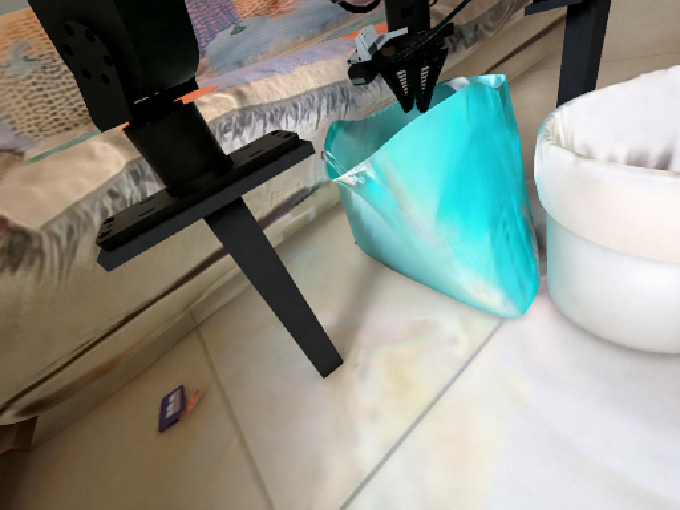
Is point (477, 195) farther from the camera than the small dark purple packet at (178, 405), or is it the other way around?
small dark purple packet at (178, 405)
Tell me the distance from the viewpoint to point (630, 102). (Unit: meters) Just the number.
0.357
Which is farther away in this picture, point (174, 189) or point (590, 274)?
point (590, 274)
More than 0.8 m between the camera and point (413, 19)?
No.
